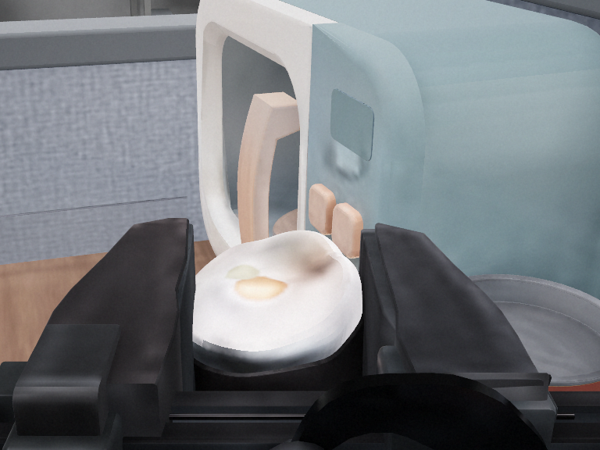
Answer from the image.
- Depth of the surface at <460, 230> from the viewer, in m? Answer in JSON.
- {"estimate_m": 0.266}
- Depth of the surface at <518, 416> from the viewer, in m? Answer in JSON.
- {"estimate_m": 0.081}
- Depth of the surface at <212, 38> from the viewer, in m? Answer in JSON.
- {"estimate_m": 0.414}
